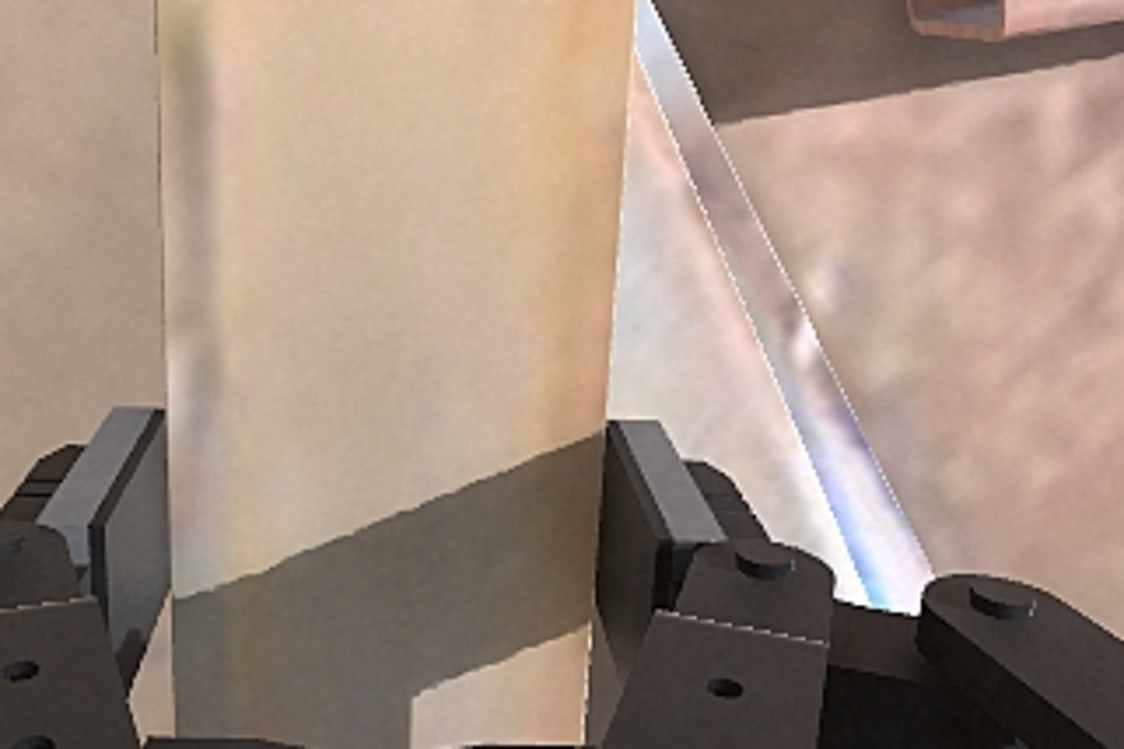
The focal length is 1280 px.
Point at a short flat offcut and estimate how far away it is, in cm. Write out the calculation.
Location: (344, 607)
Opposite edges: (161, 270), (619, 258)
Span in pixels = √((619 - 161)² + (270 - 258)²) = 458 px
True span ≈ 5.1 cm
Distance = focal length · true span / span in pixels = 1280 · 5.1 / 458 = 14.3 cm
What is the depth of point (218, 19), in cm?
13.5
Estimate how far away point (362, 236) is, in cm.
14.2
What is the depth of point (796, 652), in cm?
8.8
